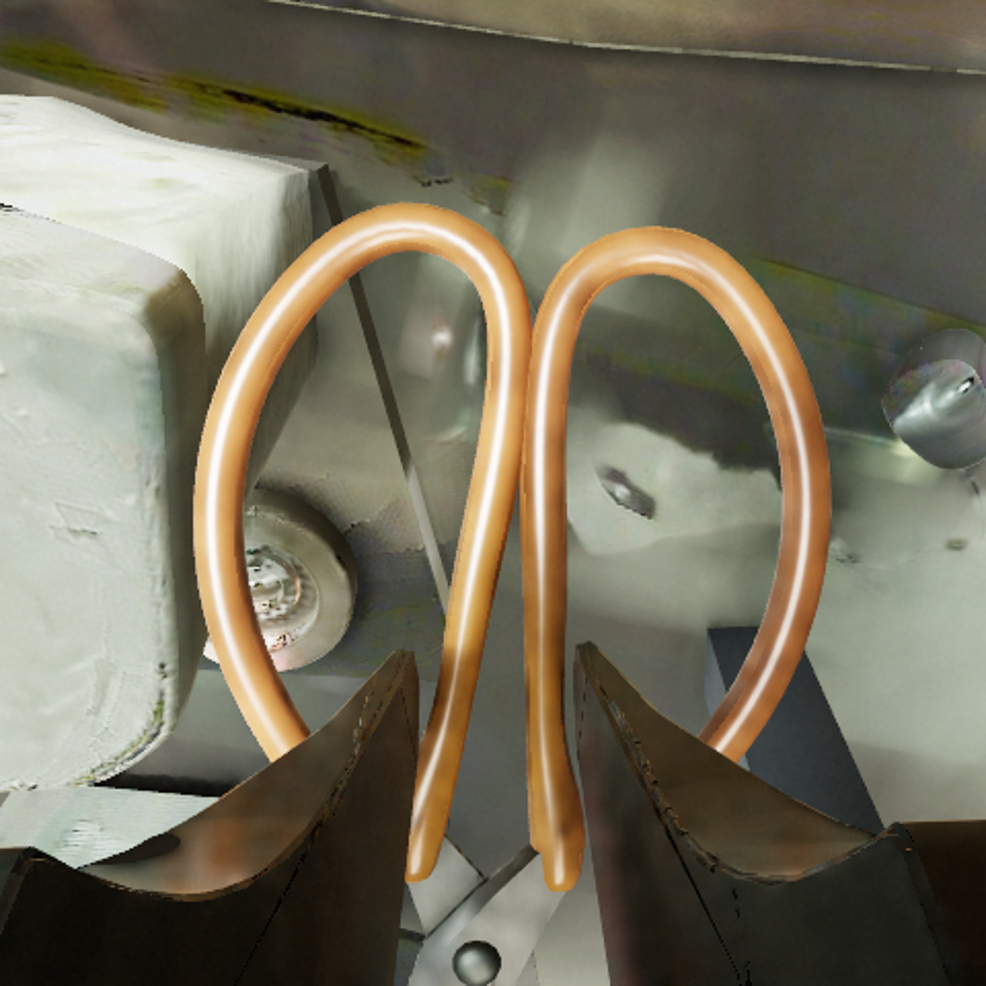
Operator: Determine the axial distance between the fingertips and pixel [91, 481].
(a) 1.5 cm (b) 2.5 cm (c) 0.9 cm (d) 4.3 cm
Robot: d
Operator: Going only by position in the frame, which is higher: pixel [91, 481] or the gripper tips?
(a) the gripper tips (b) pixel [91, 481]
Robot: b
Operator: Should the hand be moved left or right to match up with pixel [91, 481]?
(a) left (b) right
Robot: a
